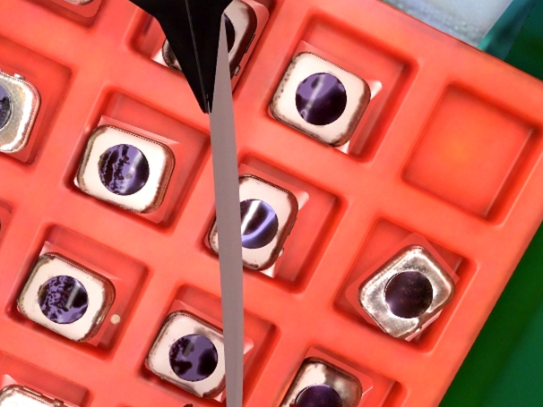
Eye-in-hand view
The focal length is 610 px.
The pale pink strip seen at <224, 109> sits 21.3 centimetres from the camera.
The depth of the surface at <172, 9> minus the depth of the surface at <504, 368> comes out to -22.2 centimetres.
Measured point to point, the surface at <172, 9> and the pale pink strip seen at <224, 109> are 8.4 centimetres apart.
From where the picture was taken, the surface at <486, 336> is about 34.9 centimetres away.
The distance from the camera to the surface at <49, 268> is 31.5 centimetres.
